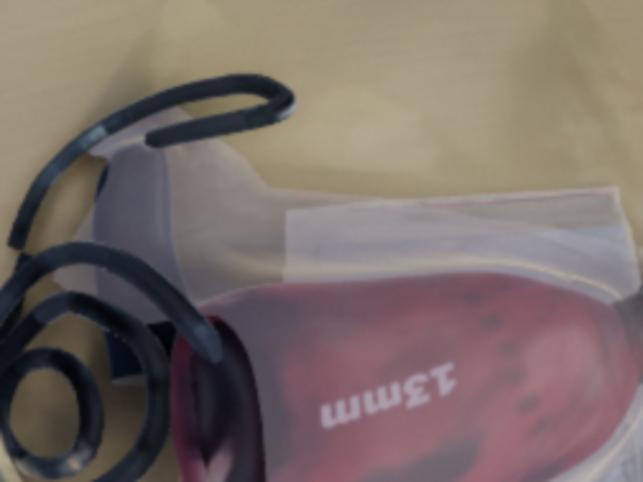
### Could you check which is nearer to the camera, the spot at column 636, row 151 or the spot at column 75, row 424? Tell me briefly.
It looks like the spot at column 75, row 424 is nearer.

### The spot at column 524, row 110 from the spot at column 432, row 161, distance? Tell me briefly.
5.3 centimeters

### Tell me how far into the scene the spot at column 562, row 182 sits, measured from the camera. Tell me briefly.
Close to 21.3 centimeters.

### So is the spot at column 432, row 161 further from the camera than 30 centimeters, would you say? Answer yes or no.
No

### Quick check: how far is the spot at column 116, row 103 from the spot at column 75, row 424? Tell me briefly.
I'd say 13.1 centimeters.

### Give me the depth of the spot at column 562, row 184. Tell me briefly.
The camera is 21.3 centimeters from the spot at column 562, row 184.

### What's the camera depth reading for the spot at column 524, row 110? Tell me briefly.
Its depth is about 22.2 centimeters.

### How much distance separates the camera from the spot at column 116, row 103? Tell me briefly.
Roughly 20.9 centimeters.

